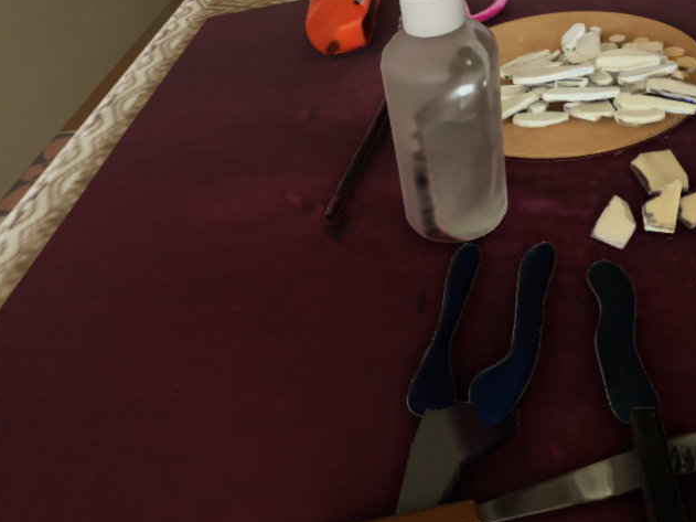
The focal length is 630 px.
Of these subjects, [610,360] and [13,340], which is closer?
[610,360]

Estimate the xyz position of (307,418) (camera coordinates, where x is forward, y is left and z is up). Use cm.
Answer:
(31.0, 2.0, -7.7)

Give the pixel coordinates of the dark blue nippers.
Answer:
(640, 403)

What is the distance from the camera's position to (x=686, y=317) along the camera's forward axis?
0.306 meters

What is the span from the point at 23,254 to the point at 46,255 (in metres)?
0.024

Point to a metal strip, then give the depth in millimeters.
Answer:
(550, 493), 255 millimeters

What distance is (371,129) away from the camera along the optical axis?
0.466 metres

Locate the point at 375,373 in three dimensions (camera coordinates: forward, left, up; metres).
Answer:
(0.321, -0.014, -0.057)

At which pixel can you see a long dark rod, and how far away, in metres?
(348, 187), 0.426 metres

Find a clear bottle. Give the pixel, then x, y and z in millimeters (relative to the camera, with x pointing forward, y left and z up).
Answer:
(435,132), at (321, -44, 65)

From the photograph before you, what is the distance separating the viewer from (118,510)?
294 mm

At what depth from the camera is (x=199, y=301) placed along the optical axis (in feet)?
1.270

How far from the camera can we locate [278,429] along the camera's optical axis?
30.9 centimetres

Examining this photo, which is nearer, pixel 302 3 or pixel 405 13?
pixel 405 13

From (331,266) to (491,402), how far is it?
0.142 metres

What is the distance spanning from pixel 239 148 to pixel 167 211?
82 mm

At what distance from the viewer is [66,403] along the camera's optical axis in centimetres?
35.0

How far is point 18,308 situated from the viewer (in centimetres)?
42.0

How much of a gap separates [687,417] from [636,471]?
38 millimetres

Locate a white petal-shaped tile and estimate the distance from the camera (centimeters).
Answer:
[545, 74], 44.3 centimeters

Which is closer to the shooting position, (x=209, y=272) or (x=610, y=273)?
(x=610, y=273)

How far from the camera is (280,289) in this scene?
0.380 m

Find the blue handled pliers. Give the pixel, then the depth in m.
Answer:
(431,472), 0.265 m
